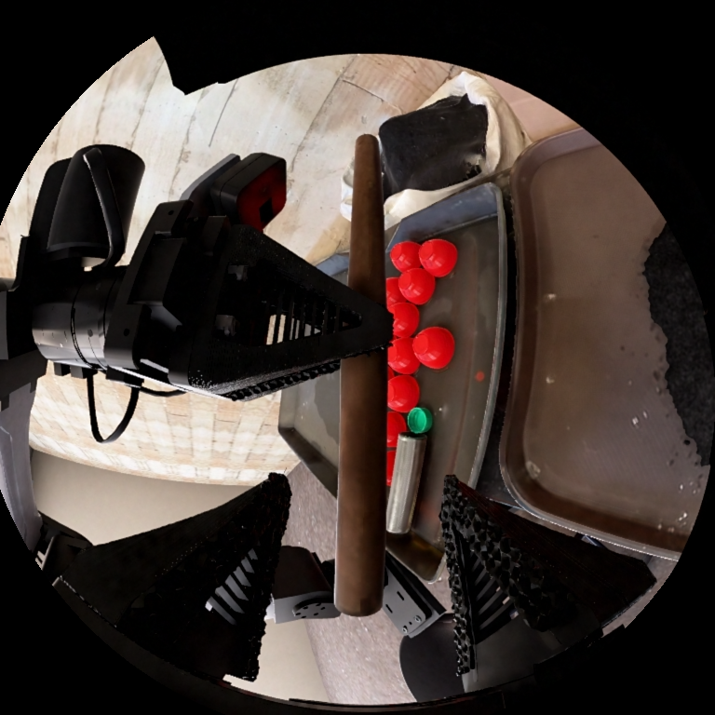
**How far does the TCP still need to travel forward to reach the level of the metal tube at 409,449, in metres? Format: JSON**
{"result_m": 0.132}

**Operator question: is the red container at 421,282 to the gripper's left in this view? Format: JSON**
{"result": false}

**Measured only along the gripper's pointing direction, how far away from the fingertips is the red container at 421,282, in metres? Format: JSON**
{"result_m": 0.203}

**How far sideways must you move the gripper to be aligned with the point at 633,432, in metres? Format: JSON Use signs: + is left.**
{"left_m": -0.169}

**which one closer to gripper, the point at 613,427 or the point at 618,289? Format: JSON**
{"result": "point at 613,427"}

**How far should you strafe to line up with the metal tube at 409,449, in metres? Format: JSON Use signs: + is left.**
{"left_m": -0.041}

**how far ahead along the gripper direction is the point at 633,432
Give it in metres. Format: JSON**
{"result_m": 0.011}

